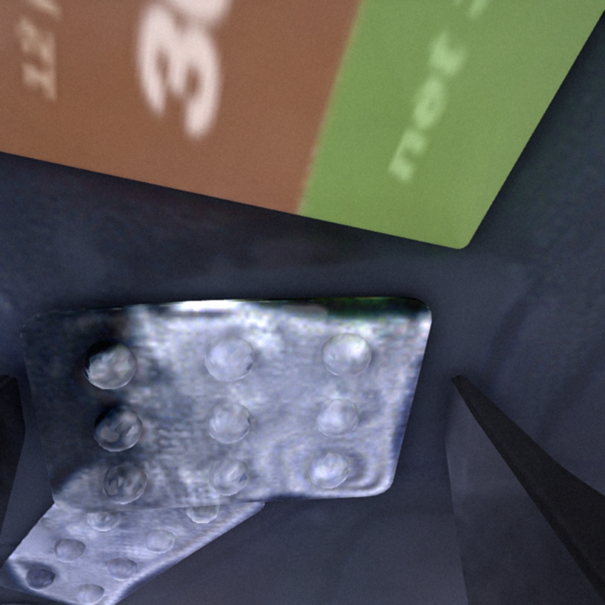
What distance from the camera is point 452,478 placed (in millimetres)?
94

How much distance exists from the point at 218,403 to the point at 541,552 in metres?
0.054

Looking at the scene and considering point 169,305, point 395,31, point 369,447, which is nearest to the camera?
point 395,31

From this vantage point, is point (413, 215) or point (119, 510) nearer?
point (413, 215)

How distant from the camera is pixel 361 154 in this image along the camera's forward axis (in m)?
0.068

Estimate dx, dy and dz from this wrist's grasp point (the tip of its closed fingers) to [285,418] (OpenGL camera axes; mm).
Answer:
(9, -3, -2)

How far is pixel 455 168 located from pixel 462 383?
0.038 meters

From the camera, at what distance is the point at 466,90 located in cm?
6.3

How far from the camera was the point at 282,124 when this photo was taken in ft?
0.215

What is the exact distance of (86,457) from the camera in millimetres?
102

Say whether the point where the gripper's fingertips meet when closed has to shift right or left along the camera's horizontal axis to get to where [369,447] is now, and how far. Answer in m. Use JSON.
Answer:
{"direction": "right", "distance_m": 0.025}

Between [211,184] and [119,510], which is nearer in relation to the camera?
[211,184]

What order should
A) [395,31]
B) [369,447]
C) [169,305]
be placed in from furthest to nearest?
[369,447], [169,305], [395,31]

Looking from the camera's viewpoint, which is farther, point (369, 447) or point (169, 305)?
point (369, 447)

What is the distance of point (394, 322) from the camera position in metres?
0.089

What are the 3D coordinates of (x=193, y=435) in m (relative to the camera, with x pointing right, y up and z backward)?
(-0.020, -0.024, -0.101)

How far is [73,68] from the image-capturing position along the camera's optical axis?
61 mm

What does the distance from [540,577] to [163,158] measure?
65mm

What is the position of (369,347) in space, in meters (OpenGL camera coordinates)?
(0.011, -0.007, -0.091)

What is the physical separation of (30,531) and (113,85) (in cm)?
11.3

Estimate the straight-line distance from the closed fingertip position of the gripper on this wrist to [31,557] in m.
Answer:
0.083

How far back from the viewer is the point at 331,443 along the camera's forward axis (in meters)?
0.106

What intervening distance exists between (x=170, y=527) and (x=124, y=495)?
0.033 m

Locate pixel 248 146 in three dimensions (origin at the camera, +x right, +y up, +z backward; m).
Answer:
(-0.006, 0.019, -0.068)

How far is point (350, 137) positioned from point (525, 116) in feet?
0.068

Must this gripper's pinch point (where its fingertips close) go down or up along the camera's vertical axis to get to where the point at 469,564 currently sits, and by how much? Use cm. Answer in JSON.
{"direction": "down", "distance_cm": 2.1}

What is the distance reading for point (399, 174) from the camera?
0.230 ft
